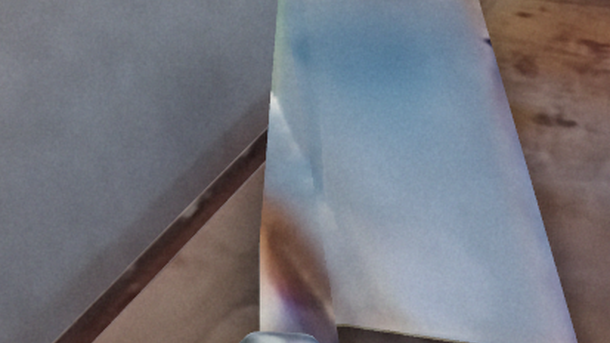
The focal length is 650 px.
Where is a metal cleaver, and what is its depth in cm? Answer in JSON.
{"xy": [399, 252], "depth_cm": 19.5}
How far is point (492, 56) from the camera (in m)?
0.266
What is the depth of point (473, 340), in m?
0.176
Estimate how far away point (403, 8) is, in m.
0.289
